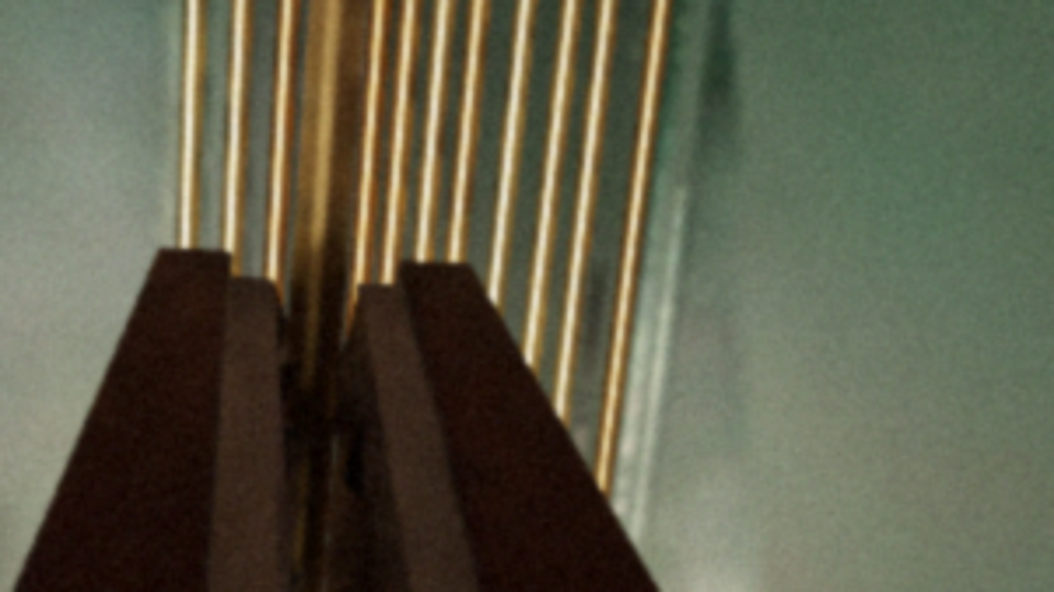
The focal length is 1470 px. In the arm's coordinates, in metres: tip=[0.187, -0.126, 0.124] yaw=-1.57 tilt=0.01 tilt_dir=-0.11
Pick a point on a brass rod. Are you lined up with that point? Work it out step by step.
Brass rod: pixel (593, 117)
Going straight down, the gripper lands at: (283, 104)
Gap right in the picture: about 0.033 m
Gap up in the picture: about 0.001 m
Picture right, in the arm's axes = (cos(yaw), sin(yaw)) = (cos(-1.57), sin(-1.57)) = (0.001, -1.000)
Picture up, in the arm's axes = (-sin(yaw), cos(yaw)) = (1.000, 0.001)
Move = gap right * picture right + gap up * picture up = 0.033 * (0.001, -1.000) + 0.001 * (1.000, 0.001) = (0.001, -0.033) m
New position = tip + move = (0.187, -0.126) + (0.001, -0.033) = (0.188, -0.159) m
Distance to move = sqrt(0.001^2 + (-0.033)^2) = 0.033 m
Lined up (within 0.02 m)? 0.033 >= 0.02, so no
